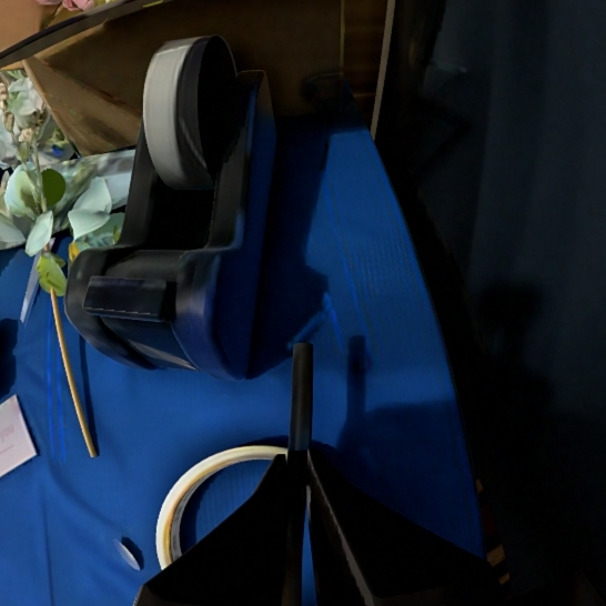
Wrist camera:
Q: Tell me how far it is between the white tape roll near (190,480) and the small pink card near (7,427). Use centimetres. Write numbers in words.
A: twelve centimetres
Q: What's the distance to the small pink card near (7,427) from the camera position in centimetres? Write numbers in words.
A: sixteen centimetres
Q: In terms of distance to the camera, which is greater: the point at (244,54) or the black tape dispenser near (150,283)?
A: the point at (244,54)
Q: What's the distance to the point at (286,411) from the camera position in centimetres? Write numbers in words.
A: seventeen centimetres
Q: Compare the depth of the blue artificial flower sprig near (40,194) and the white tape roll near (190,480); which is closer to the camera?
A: the white tape roll
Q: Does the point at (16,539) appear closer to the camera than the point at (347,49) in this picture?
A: yes
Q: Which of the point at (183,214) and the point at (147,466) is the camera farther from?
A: the point at (183,214)
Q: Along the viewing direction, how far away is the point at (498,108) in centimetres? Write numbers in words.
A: twenty-one centimetres
